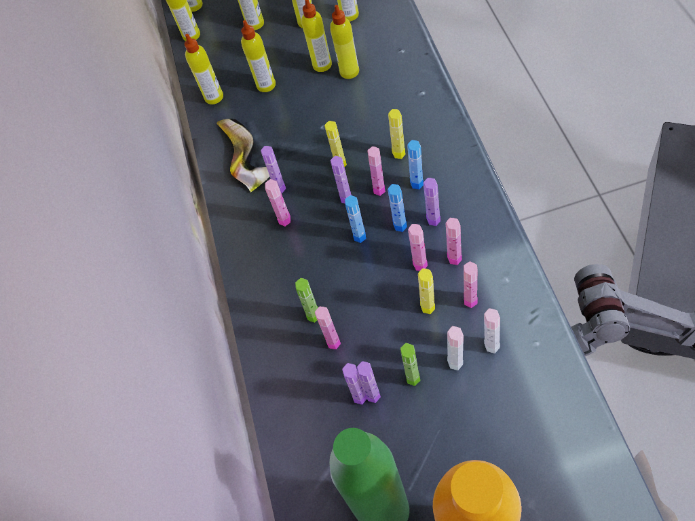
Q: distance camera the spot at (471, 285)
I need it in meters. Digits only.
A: 0.805
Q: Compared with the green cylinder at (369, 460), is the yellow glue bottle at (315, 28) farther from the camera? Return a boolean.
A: true
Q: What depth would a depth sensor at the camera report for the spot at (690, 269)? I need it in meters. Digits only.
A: 1.766
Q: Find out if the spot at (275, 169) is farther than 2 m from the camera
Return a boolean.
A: false
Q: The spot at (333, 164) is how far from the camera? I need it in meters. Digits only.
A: 0.882
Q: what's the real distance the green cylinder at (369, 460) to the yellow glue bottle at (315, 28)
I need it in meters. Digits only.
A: 0.623
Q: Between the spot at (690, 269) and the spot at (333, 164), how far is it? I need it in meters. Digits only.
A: 1.207
